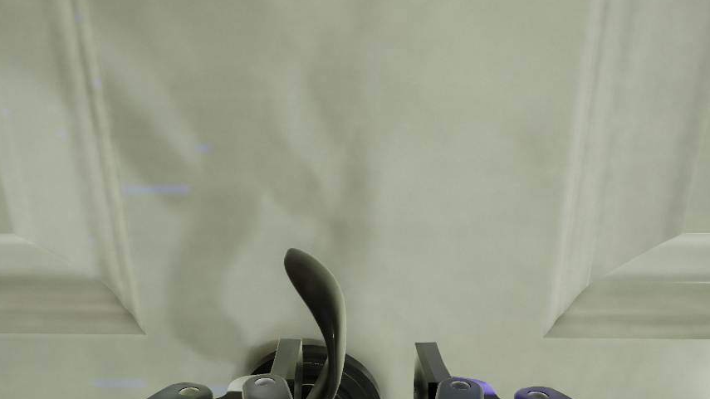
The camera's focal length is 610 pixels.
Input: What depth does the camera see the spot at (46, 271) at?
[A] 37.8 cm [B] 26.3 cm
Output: [B]
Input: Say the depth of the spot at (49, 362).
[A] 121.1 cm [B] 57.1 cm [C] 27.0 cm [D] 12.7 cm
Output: [C]
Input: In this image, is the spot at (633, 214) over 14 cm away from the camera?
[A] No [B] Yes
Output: [B]
